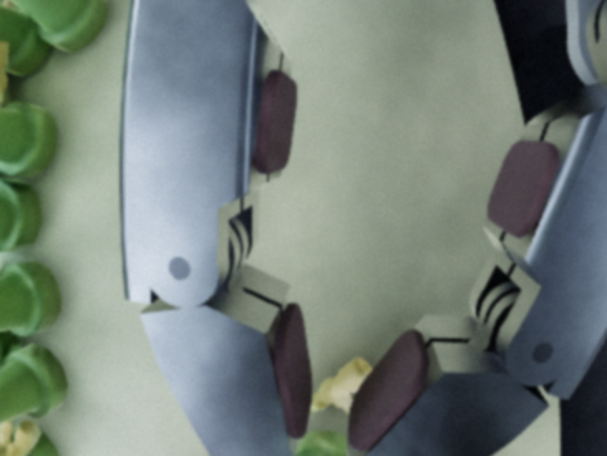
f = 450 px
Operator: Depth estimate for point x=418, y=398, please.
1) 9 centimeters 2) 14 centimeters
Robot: 1
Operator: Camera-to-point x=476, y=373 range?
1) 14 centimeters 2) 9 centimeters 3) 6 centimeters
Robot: 2
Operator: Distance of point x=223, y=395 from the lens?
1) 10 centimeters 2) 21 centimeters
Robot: 1
